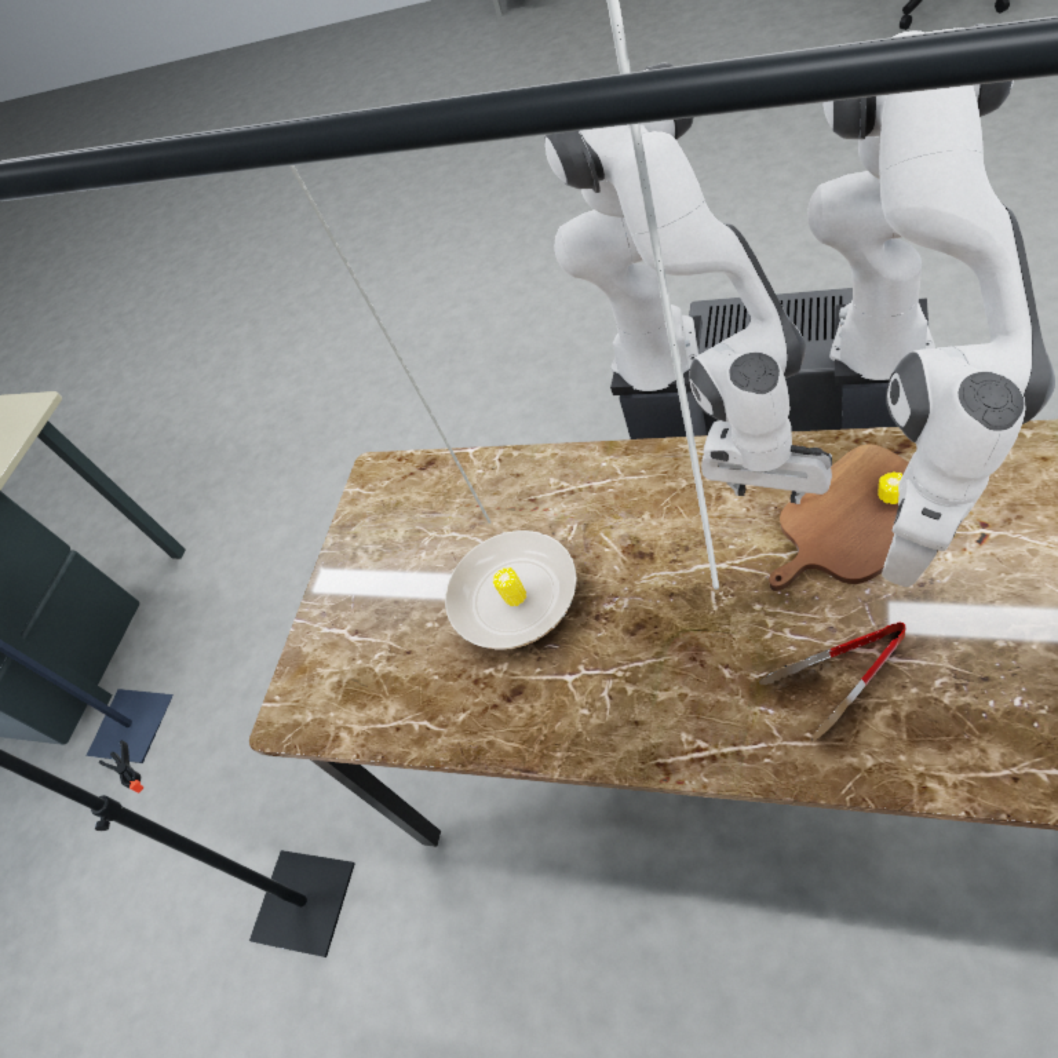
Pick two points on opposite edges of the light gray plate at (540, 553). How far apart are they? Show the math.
Real size ≈ 24.5 cm
Opposite edges: (446, 589), (574, 589)
Size in the image = 574 - 446 = 128 px
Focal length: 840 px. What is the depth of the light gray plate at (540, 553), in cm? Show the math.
Depth = focal length · real size / size in the image = 840 · 24.5 / 128 = 160.8 cm
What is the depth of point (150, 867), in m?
2.287
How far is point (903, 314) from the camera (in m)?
1.482
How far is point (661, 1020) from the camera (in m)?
1.741
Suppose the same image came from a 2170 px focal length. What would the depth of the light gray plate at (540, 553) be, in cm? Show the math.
Depth = focal length · real size / size in the image = 2170 · 24.5 / 128 = 415.4 cm
